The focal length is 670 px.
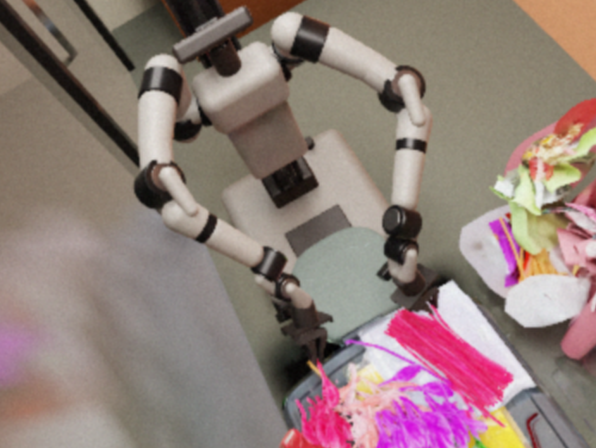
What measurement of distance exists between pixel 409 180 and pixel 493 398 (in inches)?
20.73

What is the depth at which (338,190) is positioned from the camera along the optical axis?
7.145 feet

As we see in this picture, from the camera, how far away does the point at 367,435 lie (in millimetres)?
1447

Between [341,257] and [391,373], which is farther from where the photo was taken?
[341,257]

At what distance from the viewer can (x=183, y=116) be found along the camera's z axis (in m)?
1.489

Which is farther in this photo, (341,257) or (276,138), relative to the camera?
(341,257)

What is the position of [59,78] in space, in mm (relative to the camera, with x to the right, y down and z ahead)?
(-590, -359, 1609)

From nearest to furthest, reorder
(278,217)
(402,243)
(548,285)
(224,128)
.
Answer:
(402,243) → (224,128) → (548,285) → (278,217)

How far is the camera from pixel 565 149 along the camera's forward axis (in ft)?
5.301

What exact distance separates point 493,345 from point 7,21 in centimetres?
130.5

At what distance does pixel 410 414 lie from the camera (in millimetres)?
1451

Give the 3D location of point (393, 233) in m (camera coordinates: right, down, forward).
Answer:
(0.192, 0.018, 1.364)

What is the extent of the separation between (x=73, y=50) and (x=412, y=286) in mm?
1049

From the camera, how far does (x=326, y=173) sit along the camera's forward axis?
2215 mm

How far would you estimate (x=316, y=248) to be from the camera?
189.0 cm

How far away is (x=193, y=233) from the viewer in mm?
1314

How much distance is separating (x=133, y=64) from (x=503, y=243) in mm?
1765

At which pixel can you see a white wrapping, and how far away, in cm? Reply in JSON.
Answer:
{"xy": [543, 298], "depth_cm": 181.0}
